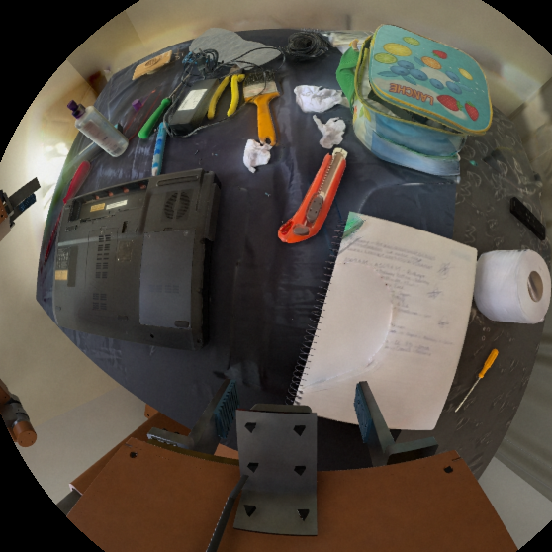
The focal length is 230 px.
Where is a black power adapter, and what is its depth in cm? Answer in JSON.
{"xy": [183, 122], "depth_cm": 27.6}
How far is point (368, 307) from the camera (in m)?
0.280
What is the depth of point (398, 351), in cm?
27.5
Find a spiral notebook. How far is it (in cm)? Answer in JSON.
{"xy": [395, 319], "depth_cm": 27.8}
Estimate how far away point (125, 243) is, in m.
0.256
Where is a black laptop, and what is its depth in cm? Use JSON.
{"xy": [88, 256], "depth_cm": 25.1}
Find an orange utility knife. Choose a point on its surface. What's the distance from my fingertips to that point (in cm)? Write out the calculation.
Where the fingertips would meet: at (295, 395), depth ≈ 15.9 cm
Orange utility knife: at (321, 203), depth ≈ 29.0 cm
Forward = object depth − fingertip depth = 29.0 − 15.9 = 13.1 cm
Right of the fingertips ≈ 2.5 cm
Down from the fingertips ≈ -19.2 cm
Distance = √(forward² + right² + down²) = √(13.1² + 2.5² + (-19.2)²) = 23.4 cm
